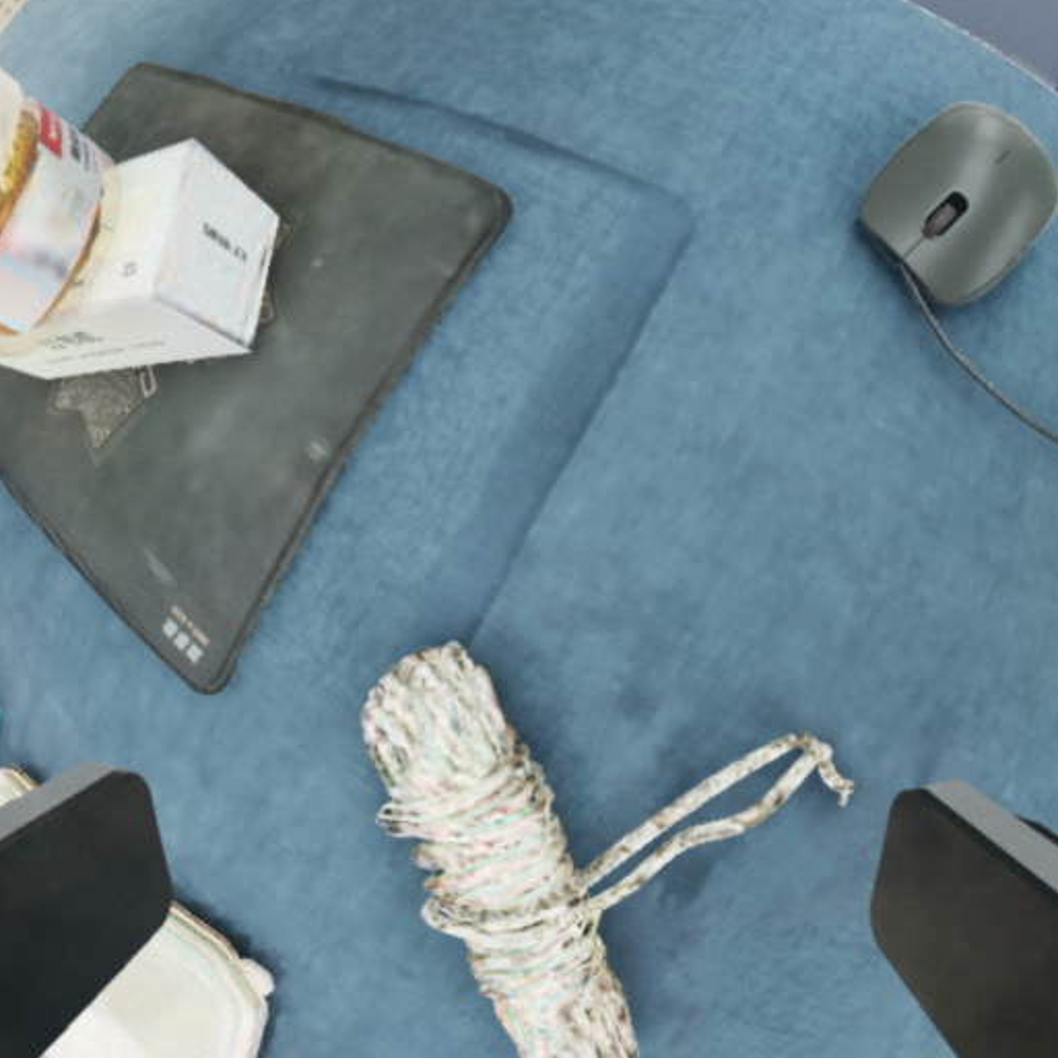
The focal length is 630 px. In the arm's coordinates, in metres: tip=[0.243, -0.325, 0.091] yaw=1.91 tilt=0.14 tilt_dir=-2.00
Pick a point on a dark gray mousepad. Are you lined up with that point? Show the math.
Dark gray mousepad: at (174, 553)
Spot straight below the gripper: (581, 665)
Error right in the image ≈ -0.155 m
Error up in the image ≈ 0.032 m
Image right, in the arm's axes = (cos(yaw), sin(yaw)) = (cos(1.91), sin(1.91)) = (-0.333, 0.943)
Image up, in the arm's axes = (-sin(yaw), cos(yaw)) = (-0.943, -0.333)
Move = error right · image right + error up · image up = -0.155 · (-0.333, 0.943) + 0.032 · (-0.943, -0.333) = (0.021, -0.157) m
Target = tip + move = (0.243, -0.325) + (0.021, -0.157) = (0.264, -0.482) m
Length of the move = √(0.021² + (-0.157)²) = 0.158 m
Lined up (within 0.02 m)? 0.158 ≥ 0.02, so no
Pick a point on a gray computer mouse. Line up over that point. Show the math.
Gray computer mouse: at (990, 176)
Spot straight below the gripper: (581, 665)
Error right in the image ≈ 0.146 m
Error up in the image ≈ 0.157 m
Image right, in the arm's axes = (cos(yaw), sin(yaw)) = (cos(1.91), sin(1.91)) = (-0.333, 0.943)
Image up, in the arm's axes = (-sin(yaw), cos(yaw)) = (-0.943, -0.333)
Move = error right · image right + error up · image up = 0.146 · (-0.333, 0.943) + 0.157 · (-0.943, -0.333) = (-0.197, 0.085) m
Target = tip + move = (0.243, -0.325) + (-0.197, 0.085) = (0.046, -0.240) m
Length of the move = √((-0.197)² + 0.085²) = 0.215 m
Lined up already (within 0.02 m)? 0.215 ≥ 0.02, so no
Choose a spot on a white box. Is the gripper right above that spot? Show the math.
White box: at (182, 283)
Spot straight below the gripper: (581, 665)
Error right in the image ≈ -0.124 m
Error up in the image ≈ 0.118 m
Image right, in the arm's axes = (cos(yaw), sin(yaw)) = (cos(1.91), sin(1.91)) = (-0.333, 0.943)
Image up, in the arm's axes = (-sin(yaw), cos(yaw)) = (-0.943, -0.333)
Move = error right · image right + error up · image up = -0.124 · (-0.333, 0.943) + 0.118 · (-0.943, -0.333) = (-0.070, -0.156) m
Target = tip + move = (0.243, -0.325) + (-0.070, -0.156) = (0.173, -0.481) m
Length of the move = √((-0.070)² + (-0.156)²) = 0.171 m
Lined up (within 0.02 m)? 0.171 ≥ 0.02, so no
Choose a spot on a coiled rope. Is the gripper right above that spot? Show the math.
Coiled rope: at (506, 904)
Spot straight below the gripper: (581, 665)
Error right in the image ≈ -0.020 m
Error up in the image ≈ -0.067 m
Image right, in the arm's axes = (cos(yaw), sin(yaw)) = (cos(1.91), sin(1.91)) = (-0.333, 0.943)
Image up, in the arm's axes = (-sin(yaw), cos(yaw)) = (-0.943, -0.333)
Move = error right · image right + error up · image up = -0.020 · (-0.333, 0.943) + (-0.067) · (-0.943, -0.333) = (0.070, 0.003) m
Target = tip + move = (0.243, -0.325) + (0.070, 0.003) = (0.313, -0.322) m
Length of the move = √(0.070² + 0.003²) = 0.070 m
Lined up (within 0.02 m)? 0.070 ≥ 0.02, so no
